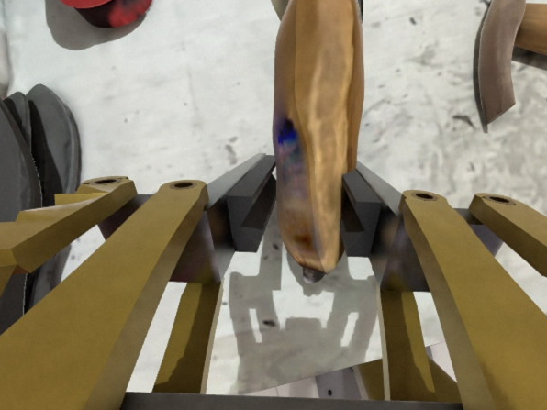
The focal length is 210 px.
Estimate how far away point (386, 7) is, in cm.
17.1
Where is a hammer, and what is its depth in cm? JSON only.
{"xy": [508, 16], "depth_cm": 13.9}
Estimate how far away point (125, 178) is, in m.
0.053
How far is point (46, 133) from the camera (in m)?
0.171
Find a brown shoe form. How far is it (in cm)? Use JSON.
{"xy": [306, 222], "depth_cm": 8.6}
